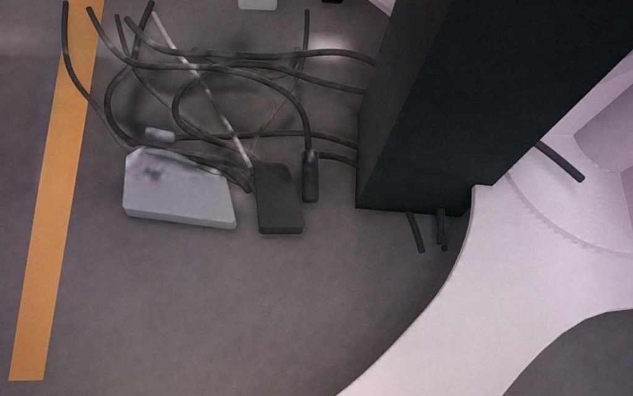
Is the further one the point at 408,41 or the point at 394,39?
the point at 394,39

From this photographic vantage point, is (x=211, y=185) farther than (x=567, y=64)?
Yes

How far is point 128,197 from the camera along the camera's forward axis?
710 mm

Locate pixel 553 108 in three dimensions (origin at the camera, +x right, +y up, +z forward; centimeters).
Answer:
(20.1, 7.6, 50.0)

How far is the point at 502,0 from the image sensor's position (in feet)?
1.236

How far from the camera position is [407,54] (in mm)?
511

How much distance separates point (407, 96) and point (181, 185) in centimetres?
34.0

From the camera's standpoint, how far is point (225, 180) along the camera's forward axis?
0.729 metres

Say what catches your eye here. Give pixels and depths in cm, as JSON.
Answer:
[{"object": "white flat box", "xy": [145, 190], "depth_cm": 71.5}, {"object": "black power brick", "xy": [287, 207], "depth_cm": 72.4}]

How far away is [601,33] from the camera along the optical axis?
0.403 metres

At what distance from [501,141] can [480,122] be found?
0.046 meters

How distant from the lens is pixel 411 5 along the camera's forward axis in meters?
0.511

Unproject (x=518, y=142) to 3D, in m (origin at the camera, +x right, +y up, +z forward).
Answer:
(0.193, 0.053, 0.562)

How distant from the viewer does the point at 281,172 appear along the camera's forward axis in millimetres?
740

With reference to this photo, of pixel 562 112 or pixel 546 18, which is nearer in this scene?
pixel 546 18

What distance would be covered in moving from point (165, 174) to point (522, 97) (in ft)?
1.415

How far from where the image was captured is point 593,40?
41.0cm

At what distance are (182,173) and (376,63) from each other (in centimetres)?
27.1
